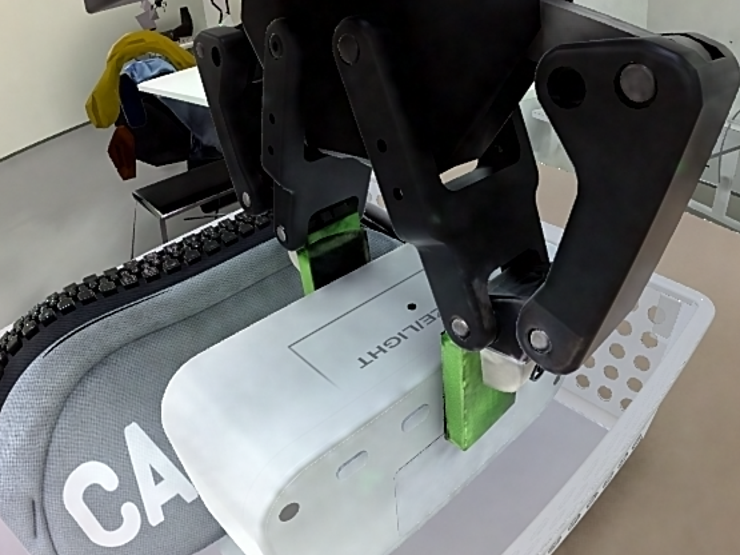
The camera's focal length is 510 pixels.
Camera-to-spot at 599,287 range (centimeters)? Just the number. Answer: 7.0
Camera-to-spot at 198,315 range (centimeters)? Just the number. Answer: 18.1
Camera-to-spot at 674,199 range (centimeters)? Just the number. Answer: 6.4
Camera-to-spot at 319,40 range (centimeters)? Just the number. Answer: 9.7
Camera-to-spot at 571,258 range (centimeters)? Just the number. Answer: 7.2
